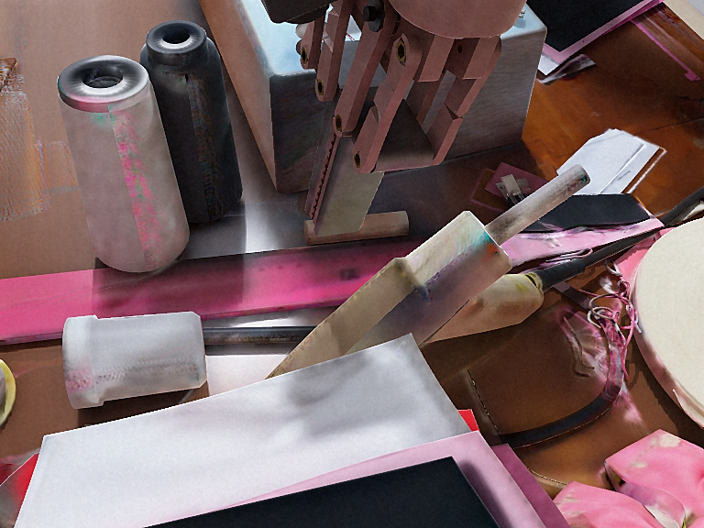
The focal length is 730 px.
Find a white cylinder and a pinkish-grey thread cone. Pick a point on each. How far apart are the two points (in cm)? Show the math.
White cylinder: at (138, 365), depth ≈ 32.9 cm
Pinkish-grey thread cone: at (127, 182), depth ≈ 35.3 cm
Difference across the image ≈ 8.5 cm
Depth difference = 35.3 - 32.9 = 2.4 cm
Straight-line distance = √(difference across the image² + depth difference²) = √(8.5² + 2.4²) = 8.8 cm
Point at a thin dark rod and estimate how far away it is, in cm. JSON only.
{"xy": [266, 336], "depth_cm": 37.1}
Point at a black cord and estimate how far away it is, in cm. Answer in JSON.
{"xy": [684, 203], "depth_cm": 45.0}
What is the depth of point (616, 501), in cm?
30.5
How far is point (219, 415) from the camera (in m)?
0.223
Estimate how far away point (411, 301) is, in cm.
29.5
